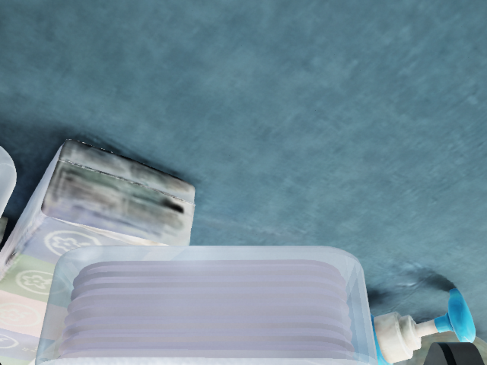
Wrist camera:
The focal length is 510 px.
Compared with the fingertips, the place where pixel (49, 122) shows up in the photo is higher.
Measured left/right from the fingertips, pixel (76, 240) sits 8.0 cm left.
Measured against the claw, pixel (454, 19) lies right.
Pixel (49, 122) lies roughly 19.7 cm from the fingertips.
